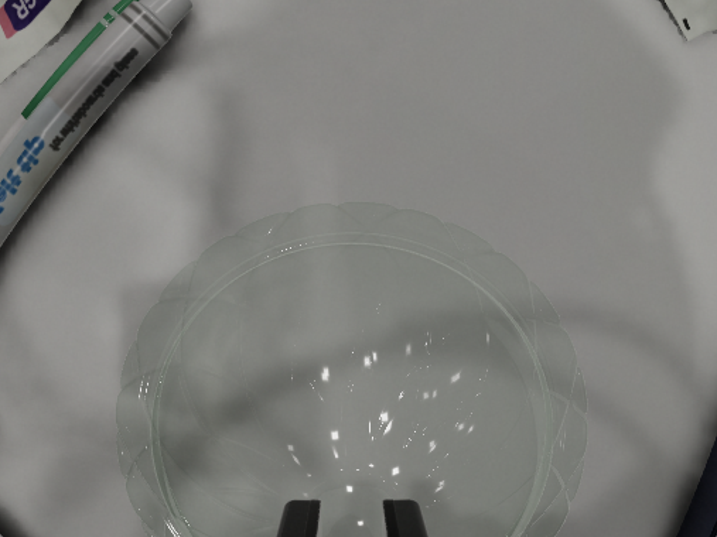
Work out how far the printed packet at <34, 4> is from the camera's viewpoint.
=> 13.1cm
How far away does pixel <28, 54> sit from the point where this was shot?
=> 13.5cm
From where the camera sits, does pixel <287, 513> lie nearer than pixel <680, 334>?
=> yes
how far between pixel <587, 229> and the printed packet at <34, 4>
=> 17.4cm
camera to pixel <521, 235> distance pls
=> 14.0cm
